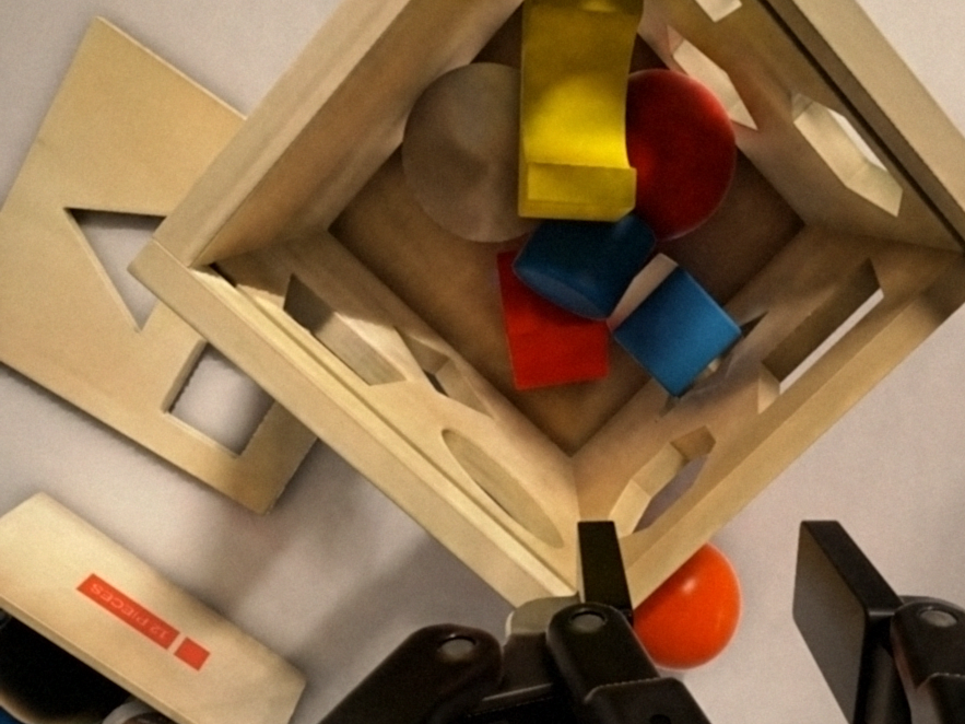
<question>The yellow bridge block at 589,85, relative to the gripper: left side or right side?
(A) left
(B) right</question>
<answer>A</answer>
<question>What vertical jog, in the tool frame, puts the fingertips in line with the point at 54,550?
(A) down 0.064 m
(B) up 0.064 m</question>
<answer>A</answer>
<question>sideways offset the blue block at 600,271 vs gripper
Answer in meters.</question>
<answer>Left 0.014 m</answer>
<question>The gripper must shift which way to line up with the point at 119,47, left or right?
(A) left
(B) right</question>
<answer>A</answer>
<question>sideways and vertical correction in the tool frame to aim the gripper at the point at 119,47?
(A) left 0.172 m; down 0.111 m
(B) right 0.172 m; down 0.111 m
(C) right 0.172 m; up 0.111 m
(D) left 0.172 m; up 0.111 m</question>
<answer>D</answer>
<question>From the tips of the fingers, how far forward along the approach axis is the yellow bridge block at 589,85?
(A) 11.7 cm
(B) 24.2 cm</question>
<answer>A</answer>
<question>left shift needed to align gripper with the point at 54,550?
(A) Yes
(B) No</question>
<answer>A</answer>
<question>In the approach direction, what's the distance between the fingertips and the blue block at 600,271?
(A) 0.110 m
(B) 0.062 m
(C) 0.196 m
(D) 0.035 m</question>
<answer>A</answer>
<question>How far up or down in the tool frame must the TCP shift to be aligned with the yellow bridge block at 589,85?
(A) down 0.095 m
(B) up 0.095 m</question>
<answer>B</answer>
